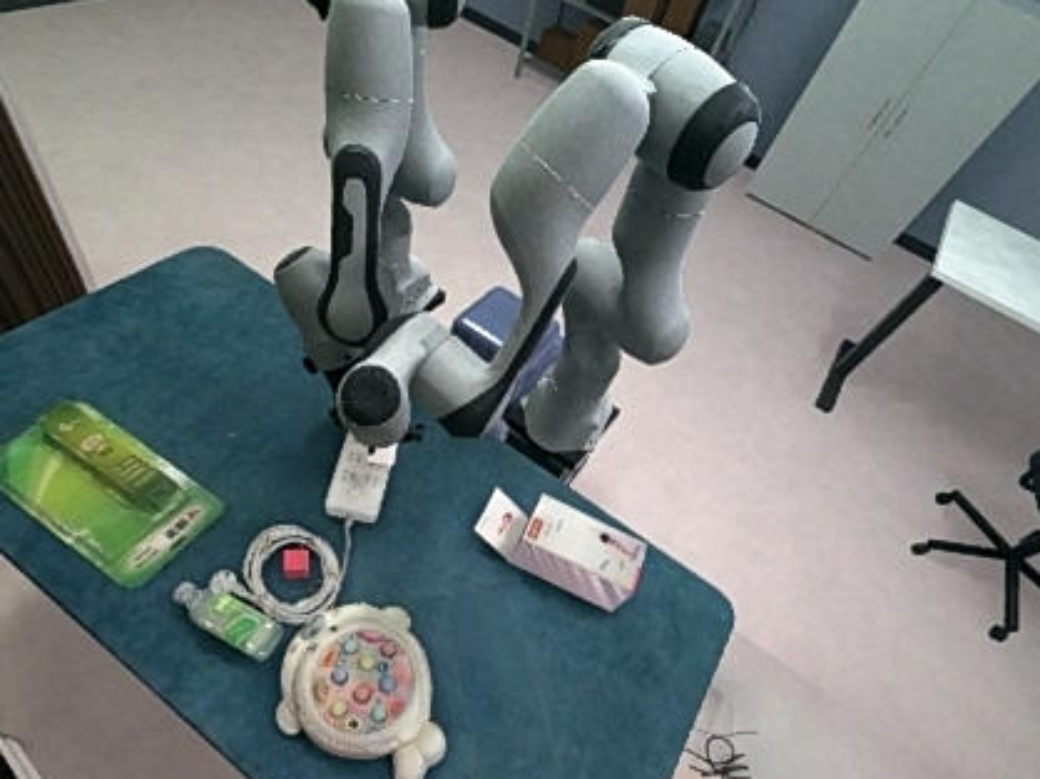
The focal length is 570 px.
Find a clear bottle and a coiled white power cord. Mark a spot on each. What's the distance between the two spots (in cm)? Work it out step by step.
Clear bottle: at (225, 625), depth ≈ 81.1 cm
Coiled white power cord: at (260, 593), depth ≈ 87.9 cm
Difference across the image ≈ 4.0 cm
Depth difference = 87.9 − 81.1 = 6.8 cm
Distance = √(difference across the image² + depth difference²) = √(4.0² + 6.8²) = 7.9 cm
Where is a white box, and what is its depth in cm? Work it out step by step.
Location: (585, 568)
Edge pixels: (485, 508), (636, 581)
Size in the image = √((636 − 485)² + (581 − 508)²) = 168 px
Real size ≈ 28.7 cm
Depth = focal length × real size ÷ size in the image = 570 × 28.7 ÷ 168 = 97.4 cm
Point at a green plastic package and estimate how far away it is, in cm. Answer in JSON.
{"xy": [115, 531], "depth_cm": 87.2}
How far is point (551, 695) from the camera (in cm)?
90.2
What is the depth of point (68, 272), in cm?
165.5
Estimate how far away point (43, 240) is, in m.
1.548
